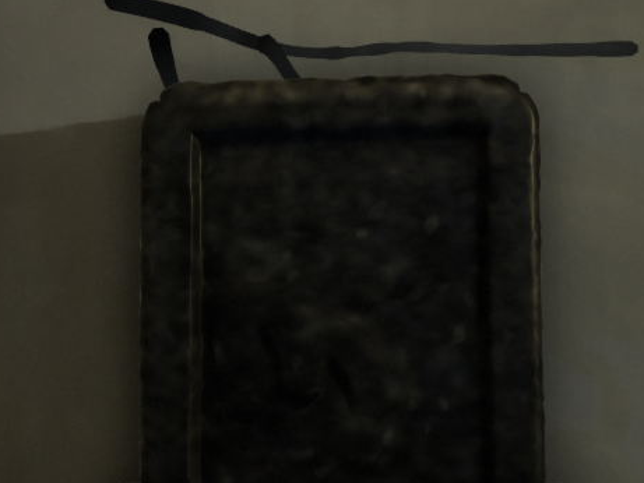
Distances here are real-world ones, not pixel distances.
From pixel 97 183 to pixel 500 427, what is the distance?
7.1 centimetres

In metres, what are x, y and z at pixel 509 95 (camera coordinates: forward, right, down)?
(0.131, 0.023, -0.018)

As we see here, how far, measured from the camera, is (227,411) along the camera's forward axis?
136 mm

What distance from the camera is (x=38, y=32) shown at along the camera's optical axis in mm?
164

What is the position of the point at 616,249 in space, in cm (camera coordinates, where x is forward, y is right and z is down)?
(16.0, 4.4, 0.1)

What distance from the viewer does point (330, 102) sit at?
0.133 meters

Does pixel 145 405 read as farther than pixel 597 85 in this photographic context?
No

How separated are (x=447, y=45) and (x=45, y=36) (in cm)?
6.0

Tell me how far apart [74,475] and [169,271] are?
0.047 metres

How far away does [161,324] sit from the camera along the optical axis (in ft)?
0.442

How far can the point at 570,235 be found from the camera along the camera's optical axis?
160mm

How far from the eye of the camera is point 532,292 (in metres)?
0.132

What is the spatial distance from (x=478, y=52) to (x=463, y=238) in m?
0.039

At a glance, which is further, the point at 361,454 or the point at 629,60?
the point at 629,60

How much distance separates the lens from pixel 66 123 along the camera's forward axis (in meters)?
0.164

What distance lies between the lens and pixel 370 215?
0.134 m

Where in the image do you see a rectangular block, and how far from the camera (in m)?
(418, 239), 0.134 m
